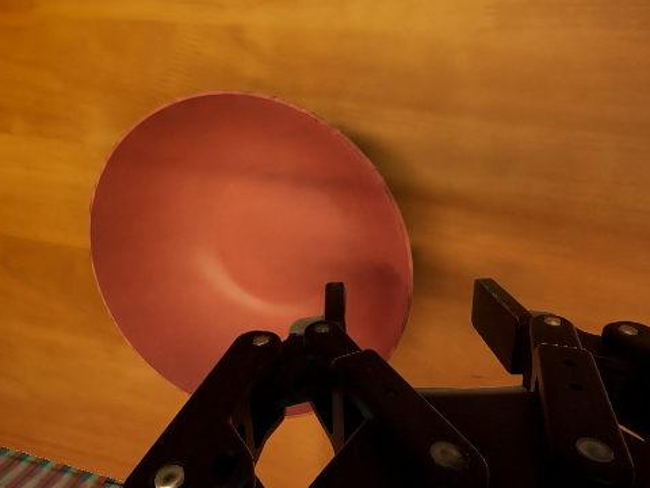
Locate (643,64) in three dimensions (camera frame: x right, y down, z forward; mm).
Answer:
(153, -86, 184)

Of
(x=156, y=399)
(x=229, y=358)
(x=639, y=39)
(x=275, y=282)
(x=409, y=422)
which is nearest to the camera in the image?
(x=409, y=422)

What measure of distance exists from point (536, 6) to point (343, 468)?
219 mm

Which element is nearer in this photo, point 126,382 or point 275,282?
point 275,282

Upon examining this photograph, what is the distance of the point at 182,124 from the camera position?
19.7cm

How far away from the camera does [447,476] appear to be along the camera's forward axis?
62mm

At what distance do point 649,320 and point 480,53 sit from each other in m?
0.175

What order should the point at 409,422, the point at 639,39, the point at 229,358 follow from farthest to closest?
the point at 639,39 → the point at 229,358 → the point at 409,422

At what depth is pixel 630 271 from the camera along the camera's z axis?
211 millimetres

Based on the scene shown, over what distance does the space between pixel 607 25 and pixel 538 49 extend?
0.030m

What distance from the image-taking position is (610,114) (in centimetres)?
19.2

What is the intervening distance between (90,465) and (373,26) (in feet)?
1.412

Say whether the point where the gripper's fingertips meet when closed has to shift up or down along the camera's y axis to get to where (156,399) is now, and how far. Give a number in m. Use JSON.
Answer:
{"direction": "down", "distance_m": 0.103}

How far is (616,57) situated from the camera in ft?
0.608

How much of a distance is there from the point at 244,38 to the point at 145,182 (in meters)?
0.100

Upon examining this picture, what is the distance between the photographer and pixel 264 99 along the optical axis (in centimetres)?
16.5

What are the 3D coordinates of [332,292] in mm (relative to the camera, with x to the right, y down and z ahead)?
(3, 19, 149)

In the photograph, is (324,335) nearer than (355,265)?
Yes

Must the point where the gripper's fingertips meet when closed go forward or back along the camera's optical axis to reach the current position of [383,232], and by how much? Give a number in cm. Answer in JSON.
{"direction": "forward", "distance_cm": 4.6}

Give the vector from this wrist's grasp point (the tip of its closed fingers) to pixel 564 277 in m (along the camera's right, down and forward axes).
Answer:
(0.101, -0.005, 0.051)

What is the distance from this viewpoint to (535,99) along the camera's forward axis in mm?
198

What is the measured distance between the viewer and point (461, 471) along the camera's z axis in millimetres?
63

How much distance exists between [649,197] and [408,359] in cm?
16.2

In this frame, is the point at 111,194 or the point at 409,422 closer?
the point at 409,422

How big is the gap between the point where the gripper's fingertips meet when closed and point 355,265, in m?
0.074

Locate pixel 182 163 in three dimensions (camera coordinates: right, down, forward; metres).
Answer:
(-0.084, -0.047, 0.226)

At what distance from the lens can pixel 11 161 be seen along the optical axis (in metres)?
0.281
